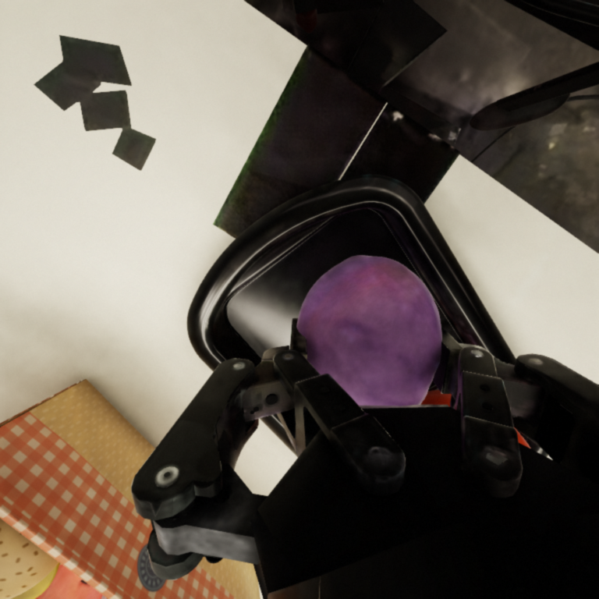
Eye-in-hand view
Input: Is point (154, 209) nearer to the point the photo was taken from than point (334, 491)?
a: No
b: Yes
Output: a: No
Input: Is point (449, 299) nearer to the point the photo was taken from than point (488, 310)?
a: Yes
b: No
Output: a: Yes
Input: Is point (500, 546) nearer to the point the photo was taken from than point (136, 157)?
a: No
b: Yes
Output: b: Yes
Input: Given 0.09 metres, is point (85, 206) nearer the camera than that?
a: Yes
b: No
Output: b: No
Input: Please determine how far apart point (154, 209) and point (136, 157) are. (in metres)
Output: 0.03 metres
Input: Between point (334, 491) and point (449, 299), how far is it?
a: 0.08 metres
b: 0.02 metres
c: 0.04 metres
d: 0.14 metres
Output: d: 0.14 metres
Input: Determine the distance from point (488, 310) to point (500, 546).
a: 0.21 metres
b: 0.12 metres
Output: a: 0.21 metres
